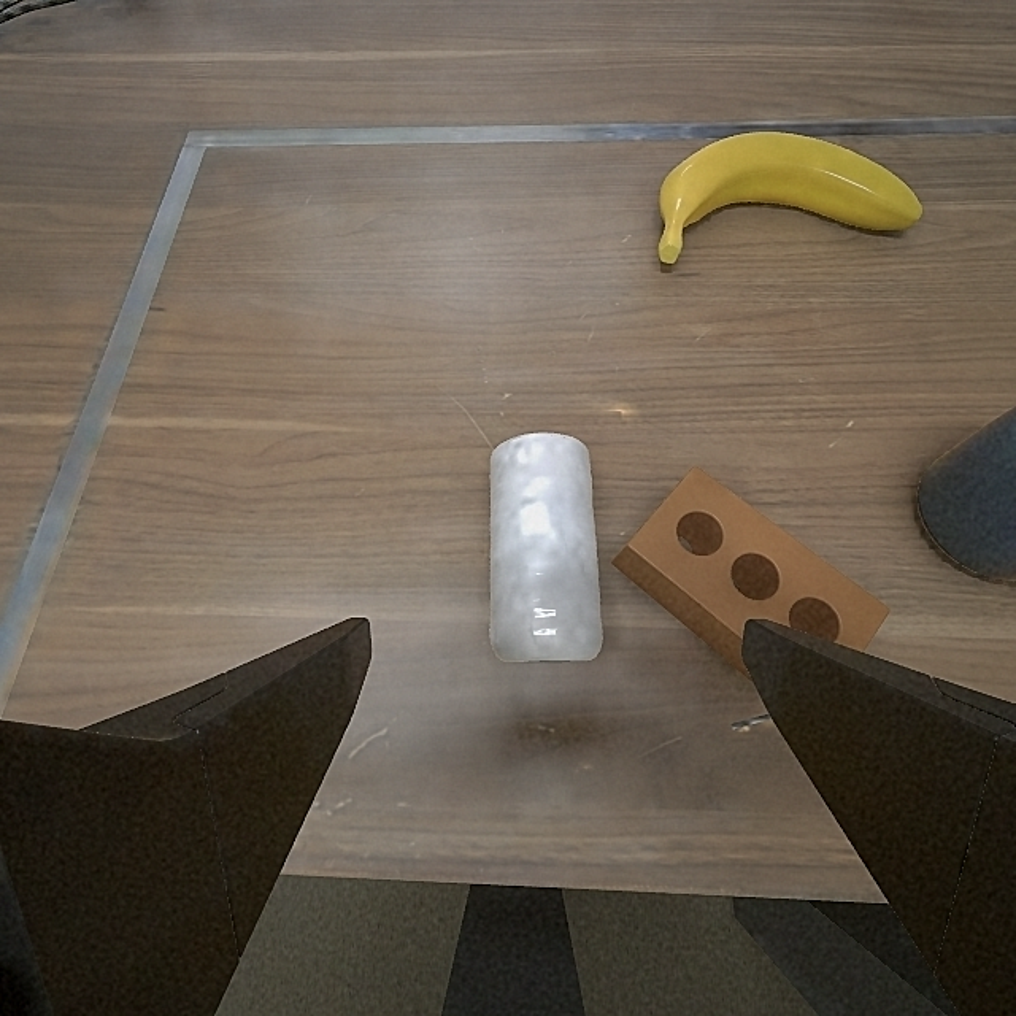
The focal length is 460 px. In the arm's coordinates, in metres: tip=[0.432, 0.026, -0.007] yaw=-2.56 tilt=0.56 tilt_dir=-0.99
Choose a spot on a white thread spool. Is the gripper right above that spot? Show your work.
White thread spool: pixel (524, 519)
Where the gripper would land: (540, 650)
Offset right in the picture: about -0.006 m
Offset up in the picture: about 0.053 m
Picture right, in the arm's axes = (cos(yaw), sin(yaw)) = (cos(-2.56), sin(-2.56)) = (-0.836, -0.549)
Picture up, in the arm's axes = (-sin(yaw), cos(yaw)) = (0.549, -0.836)
Move = offset right * picture right + offset up * picture up = -0.006 * (-0.836, -0.549) + 0.053 * (0.549, -0.836) = (0.034, -0.041) m
Target = tip + move = (0.432, 0.026) + (0.034, -0.041) = (0.466, -0.015) m
Length of the move = sqrt(0.034^2 + (-0.041)^2) = 0.053 m
Lined up (within 0.02 m)? 0.053 >= 0.02, so no
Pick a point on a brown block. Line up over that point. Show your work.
Brown block: pixel (699, 499)
Where the gripper would land: (540, 650)
Offset right in the picture: about 0.073 m
Offset up in the picture: about 0.066 m
Picture right, in the arm's axes = (cos(yaw), sin(yaw)) = (cos(-2.56), sin(-2.56)) = (-0.836, -0.549)
Picture up, in the arm's axes = (-sin(yaw), cos(yaw)) = (0.549, -0.836)
Move = offset right * picture right + offset up * picture up = 0.073 * (-0.836, -0.549) + 0.066 * (0.549, -0.836) = (-0.025, -0.095) m
Target = tip + move = (0.432, 0.026) + (-0.025, -0.095) = (0.407, -0.069) m
Length of the move = sqrt((-0.025)^2 + (-0.095)^2) = 0.098 m
Lined up to begin with (within 0.02 m)? 0.098 >= 0.02, so no
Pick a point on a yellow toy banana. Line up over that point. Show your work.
Yellow toy banana: pixel (791, 161)
Where the gripper would land: (540, 650)
Offset right in the picture: about 0.164 m
Offset up in the picture: about 0.293 m
Picture right, in the arm's axes = (cos(yaw), sin(yaw)) = (cos(-2.56), sin(-2.56)) = (-0.836, -0.549)
Picture up, in the arm's axes = (-sin(yaw), cos(yaw)) = (0.549, -0.836)
Move = offset right * picture right + offset up * picture up = 0.164 * (-0.836, -0.549) + 0.293 * (0.549, -0.836) = (0.024, -0.335) m
Target = tip + move = (0.432, 0.026) + (0.024, -0.335) = (0.456, -0.309) m
Length of the move = sqrt(0.024^2 + (-0.335)^2) = 0.336 m
Lined up to begin with (within 0.02 m)? 0.336 >= 0.02, so no
